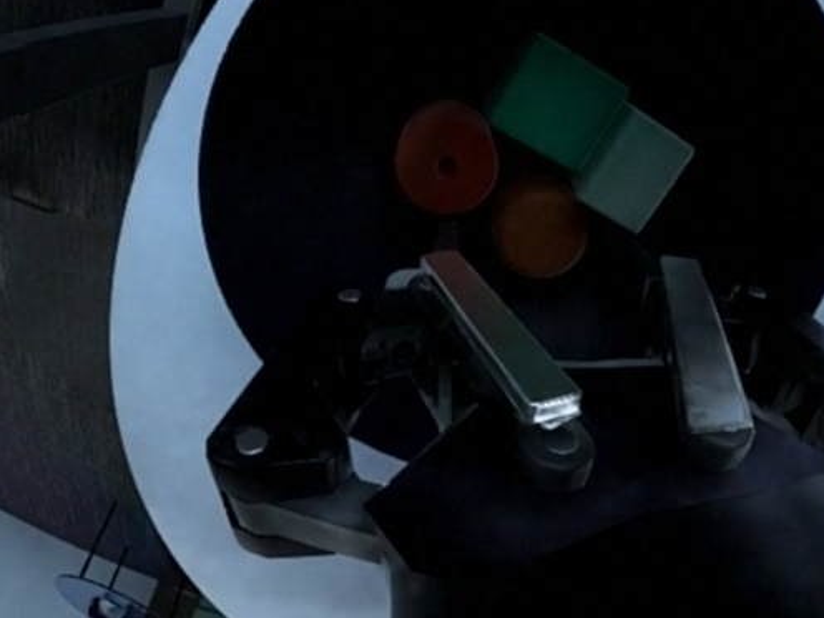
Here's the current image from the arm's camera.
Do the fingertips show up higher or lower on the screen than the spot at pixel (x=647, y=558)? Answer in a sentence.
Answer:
In the frame, the fingertips appear higher than the spot at pixel (x=647, y=558).
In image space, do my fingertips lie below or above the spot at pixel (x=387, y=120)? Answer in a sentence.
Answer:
In the picture, the fingertips are below the spot at pixel (x=387, y=120).
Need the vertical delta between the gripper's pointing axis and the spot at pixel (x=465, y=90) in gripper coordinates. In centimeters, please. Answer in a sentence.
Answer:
In the wrist camera image, the vertical offset of the spot at pixel (x=465, y=90) from the gripper's pointing line is 4 cm up.
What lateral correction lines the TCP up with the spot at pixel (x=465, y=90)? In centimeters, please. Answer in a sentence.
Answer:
The lateral offset of the spot at pixel (x=465, y=90) from the gripper fingertips is 2 cm to the left.
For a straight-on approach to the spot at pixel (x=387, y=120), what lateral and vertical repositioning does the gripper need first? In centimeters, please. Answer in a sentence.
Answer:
For the TCP to aim directly at the spot at pixel (x=387, y=120), the required in-plane correction is 5 cm to the left and 4 cm up.
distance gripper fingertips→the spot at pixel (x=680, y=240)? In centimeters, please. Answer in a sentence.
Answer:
The Euclidean distance from the gripper fingertips to the spot at pixel (x=680, y=240) is 6 cm.
